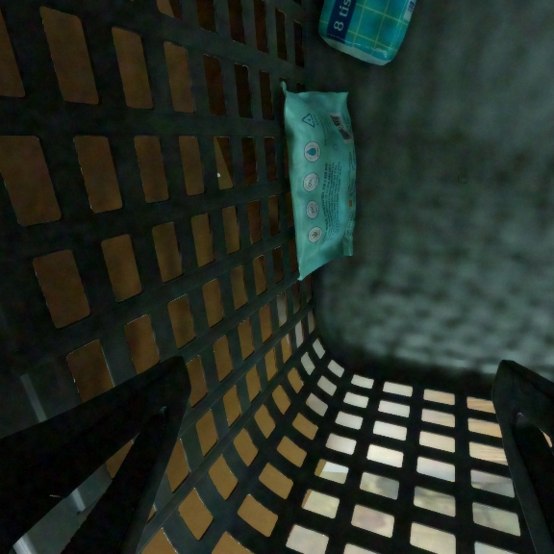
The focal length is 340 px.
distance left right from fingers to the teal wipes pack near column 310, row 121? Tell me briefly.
1.8cm to the left.
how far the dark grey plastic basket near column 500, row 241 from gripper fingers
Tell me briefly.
20.8cm away.
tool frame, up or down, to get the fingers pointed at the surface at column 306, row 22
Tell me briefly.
Move up.
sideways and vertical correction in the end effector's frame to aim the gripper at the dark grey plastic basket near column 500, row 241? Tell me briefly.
You'd move 12.4cm to the right and 1.8cm down.
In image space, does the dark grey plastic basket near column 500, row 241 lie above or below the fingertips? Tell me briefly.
In the picture, the dark grey plastic basket near column 500, row 241 is above the fingertips.
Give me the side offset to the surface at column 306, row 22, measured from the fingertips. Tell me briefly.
That's 2.4cm to the left.
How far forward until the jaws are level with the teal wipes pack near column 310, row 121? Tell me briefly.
Roughly 15.1cm ahead of the tips.
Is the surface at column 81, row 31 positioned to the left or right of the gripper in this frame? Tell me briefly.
Easy: left.
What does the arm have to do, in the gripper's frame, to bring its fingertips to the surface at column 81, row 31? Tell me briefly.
You'd move 17.6cm to the left, 11.9cm up and 19.4cm forward.
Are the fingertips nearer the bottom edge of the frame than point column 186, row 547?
No.
